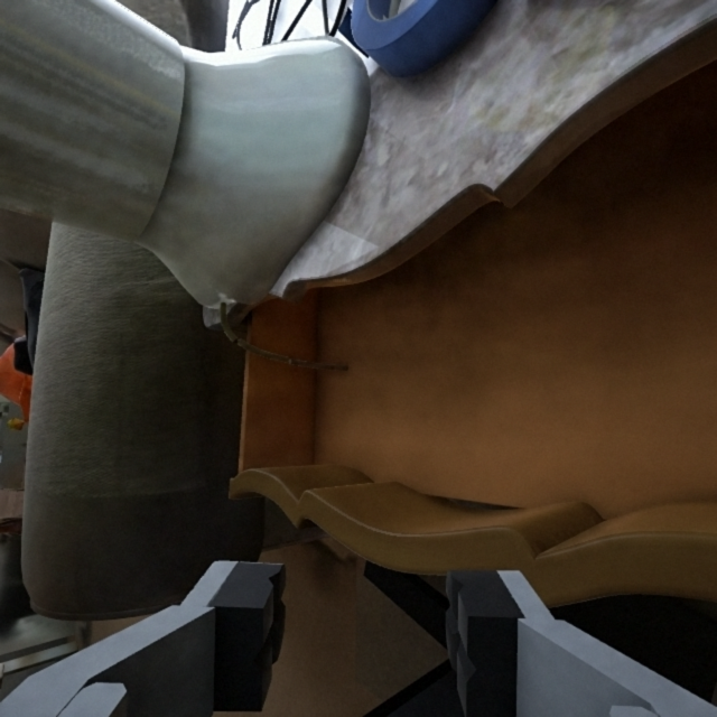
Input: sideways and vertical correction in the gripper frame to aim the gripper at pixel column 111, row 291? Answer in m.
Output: Aligning the claw with pixel column 111, row 291 in the gripper's frame takes 0.277 m to the left and 0.125 m up.
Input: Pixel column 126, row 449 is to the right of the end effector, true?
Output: Nope
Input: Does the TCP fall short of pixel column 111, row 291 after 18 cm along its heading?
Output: Yep
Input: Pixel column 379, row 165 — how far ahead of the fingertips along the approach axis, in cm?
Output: Around 14.9 cm to go.
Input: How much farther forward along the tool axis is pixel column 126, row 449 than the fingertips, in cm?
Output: About 29.5 cm.
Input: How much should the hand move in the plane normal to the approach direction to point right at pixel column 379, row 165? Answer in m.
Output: It's 0.007 m to the right and 0.171 m up in the gripper's frame.
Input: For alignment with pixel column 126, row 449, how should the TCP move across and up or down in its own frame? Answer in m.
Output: The sideways and vertical offset from the gripper's axis to pixel column 126, row 449 is 0.247 m to the left and 0.040 m down.
